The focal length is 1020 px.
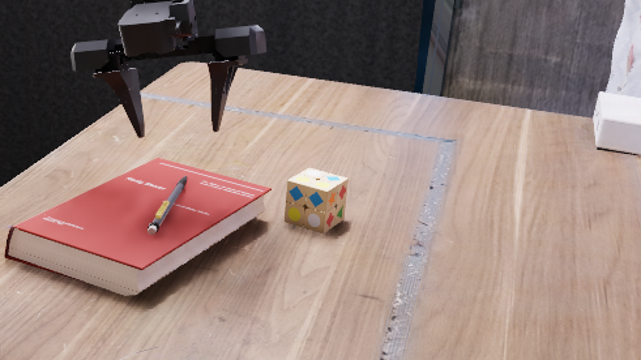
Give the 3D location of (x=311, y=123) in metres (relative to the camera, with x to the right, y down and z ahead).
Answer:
(-0.013, -0.080, 1.426)

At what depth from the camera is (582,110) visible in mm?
2725

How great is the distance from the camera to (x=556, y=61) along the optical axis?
269.8 cm

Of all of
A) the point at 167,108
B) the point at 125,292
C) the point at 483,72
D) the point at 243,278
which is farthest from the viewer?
the point at 483,72

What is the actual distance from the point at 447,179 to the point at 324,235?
0.822 ft

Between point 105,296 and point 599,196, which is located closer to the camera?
point 105,296

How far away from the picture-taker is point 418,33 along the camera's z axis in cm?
272.3

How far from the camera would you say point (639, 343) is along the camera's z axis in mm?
919

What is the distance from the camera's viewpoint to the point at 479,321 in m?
0.93

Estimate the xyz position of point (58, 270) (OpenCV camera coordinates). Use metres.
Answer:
(-0.244, 0.085, 0.935)

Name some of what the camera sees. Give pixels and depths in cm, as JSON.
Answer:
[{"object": "red book", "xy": [107, 227], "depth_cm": 95.6}, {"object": "puzzle cube", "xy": [320, 214], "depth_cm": 107.2}, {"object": "white socket box", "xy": [614, 121], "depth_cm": 140.5}]

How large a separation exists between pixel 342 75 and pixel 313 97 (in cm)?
127.2

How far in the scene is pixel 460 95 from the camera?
9.124ft

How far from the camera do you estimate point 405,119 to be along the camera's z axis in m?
1.48

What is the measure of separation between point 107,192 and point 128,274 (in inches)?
6.40

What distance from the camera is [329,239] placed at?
1067 millimetres

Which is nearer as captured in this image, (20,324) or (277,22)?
(20,324)

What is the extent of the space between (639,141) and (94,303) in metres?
0.83
